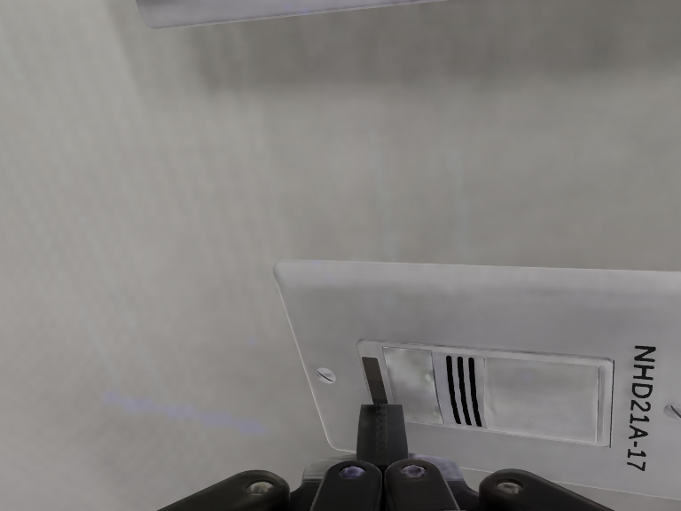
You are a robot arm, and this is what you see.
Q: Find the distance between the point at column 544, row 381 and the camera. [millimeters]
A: 156
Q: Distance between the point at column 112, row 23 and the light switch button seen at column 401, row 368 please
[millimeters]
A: 115
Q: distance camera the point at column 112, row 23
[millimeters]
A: 151
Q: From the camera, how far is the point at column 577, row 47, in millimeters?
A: 118
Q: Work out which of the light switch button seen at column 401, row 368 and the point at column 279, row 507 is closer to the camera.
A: point at column 279, row 507
